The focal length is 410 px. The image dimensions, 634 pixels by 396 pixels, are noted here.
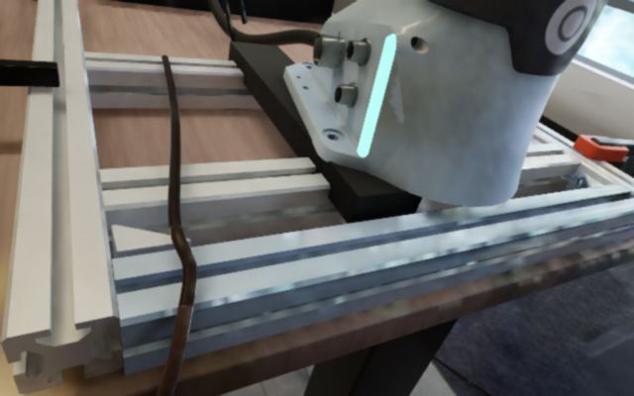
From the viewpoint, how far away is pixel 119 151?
1.044ft

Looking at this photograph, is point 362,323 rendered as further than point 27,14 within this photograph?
No

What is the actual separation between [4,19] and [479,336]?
4.288 feet

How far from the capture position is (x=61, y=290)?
0.179m

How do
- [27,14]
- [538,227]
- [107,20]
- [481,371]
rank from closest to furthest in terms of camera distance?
[538,227] < [27,14] < [107,20] < [481,371]

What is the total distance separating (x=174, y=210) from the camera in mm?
192

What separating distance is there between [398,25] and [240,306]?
0.581 ft

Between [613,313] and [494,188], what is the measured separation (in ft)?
5.234

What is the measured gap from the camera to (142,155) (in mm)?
321

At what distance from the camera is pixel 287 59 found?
0.424 metres

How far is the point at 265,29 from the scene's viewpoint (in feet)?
2.284

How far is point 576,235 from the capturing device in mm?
315

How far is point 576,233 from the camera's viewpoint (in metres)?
0.313

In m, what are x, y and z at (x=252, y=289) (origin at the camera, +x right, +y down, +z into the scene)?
(-0.030, 0.042, 0.188)

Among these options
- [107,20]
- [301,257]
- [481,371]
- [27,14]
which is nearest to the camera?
[301,257]

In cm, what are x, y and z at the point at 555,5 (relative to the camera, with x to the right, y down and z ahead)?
(11.9, -9.6, 20.6)

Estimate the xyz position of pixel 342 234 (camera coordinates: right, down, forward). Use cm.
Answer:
(1.4, 2.1, 23.5)

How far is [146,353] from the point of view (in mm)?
178

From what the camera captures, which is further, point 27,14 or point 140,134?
point 27,14

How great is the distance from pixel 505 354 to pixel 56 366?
1.294 meters

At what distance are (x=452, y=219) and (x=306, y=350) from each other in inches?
5.01

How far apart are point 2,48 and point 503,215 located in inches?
19.65

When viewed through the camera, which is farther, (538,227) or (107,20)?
(107,20)
